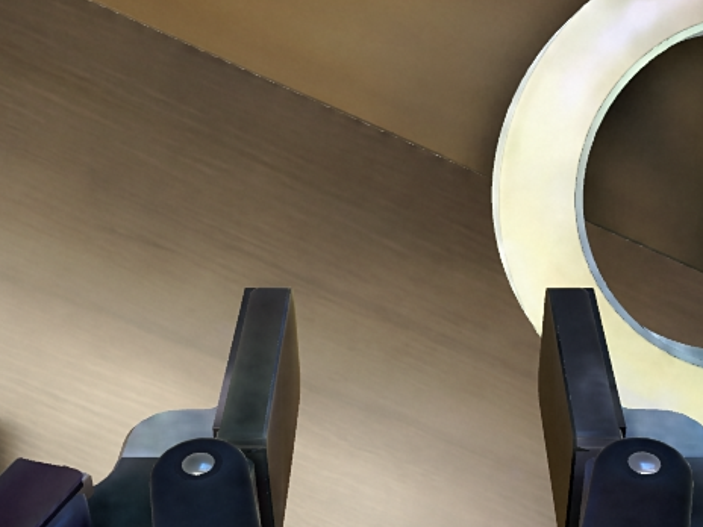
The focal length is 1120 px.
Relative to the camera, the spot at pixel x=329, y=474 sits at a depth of 412 millimeters.
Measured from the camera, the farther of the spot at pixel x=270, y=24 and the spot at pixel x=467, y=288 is the spot at pixel x=467, y=288.
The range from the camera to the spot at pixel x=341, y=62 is 267 millimeters.
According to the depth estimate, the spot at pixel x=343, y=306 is 404 millimeters from the camera.
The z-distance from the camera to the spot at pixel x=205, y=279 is 407 millimeters.
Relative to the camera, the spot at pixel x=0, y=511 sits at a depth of 131 millimeters.
